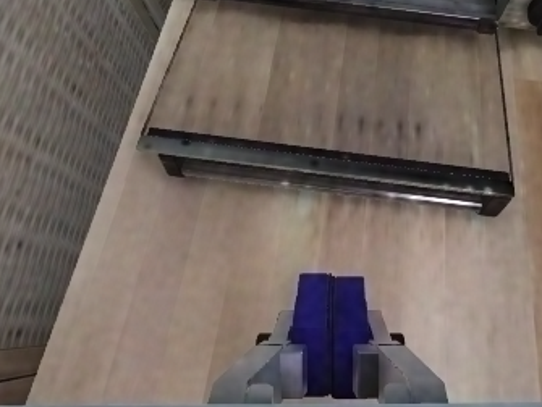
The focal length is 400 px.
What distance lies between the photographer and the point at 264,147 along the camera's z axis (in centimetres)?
30.8

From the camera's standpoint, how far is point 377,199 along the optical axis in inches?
12.54

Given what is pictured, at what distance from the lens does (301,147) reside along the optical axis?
30.5cm

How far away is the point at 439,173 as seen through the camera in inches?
11.24

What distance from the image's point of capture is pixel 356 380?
0.372 feet

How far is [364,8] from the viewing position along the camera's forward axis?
0.34 metres

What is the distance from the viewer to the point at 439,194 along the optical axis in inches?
12.11

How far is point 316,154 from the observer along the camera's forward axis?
11.88 inches
